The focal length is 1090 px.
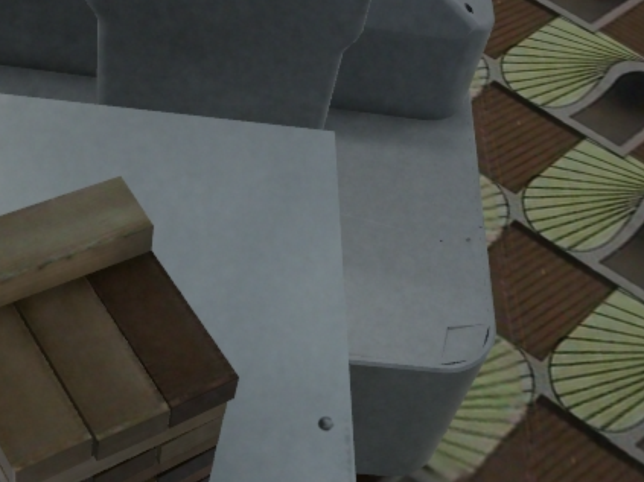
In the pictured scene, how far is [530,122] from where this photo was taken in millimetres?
1397

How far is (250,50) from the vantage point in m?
0.736

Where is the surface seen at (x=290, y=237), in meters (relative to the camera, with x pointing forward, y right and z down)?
(0.537, -0.016, -0.001)

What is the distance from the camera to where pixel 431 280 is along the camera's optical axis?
2.970ft

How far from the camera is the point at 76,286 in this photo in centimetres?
32.8

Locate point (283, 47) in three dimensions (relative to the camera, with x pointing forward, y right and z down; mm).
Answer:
(733, -26, -130)

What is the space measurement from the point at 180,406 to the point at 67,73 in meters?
0.721

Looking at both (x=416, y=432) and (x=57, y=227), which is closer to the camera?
(x=57, y=227)

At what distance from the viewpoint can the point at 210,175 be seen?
55.3cm

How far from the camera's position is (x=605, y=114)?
4.695ft

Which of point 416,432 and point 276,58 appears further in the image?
point 416,432

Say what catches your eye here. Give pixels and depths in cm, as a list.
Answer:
- brown block (114,231): 32.8 cm
- tower block (204,386): 31.5 cm

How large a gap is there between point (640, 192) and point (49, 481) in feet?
3.795

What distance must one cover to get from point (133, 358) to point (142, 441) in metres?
0.024

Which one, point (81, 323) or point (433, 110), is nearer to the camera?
point (81, 323)

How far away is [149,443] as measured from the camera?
32.4 cm

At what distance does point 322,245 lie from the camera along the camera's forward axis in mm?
538

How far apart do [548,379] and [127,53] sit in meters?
0.623
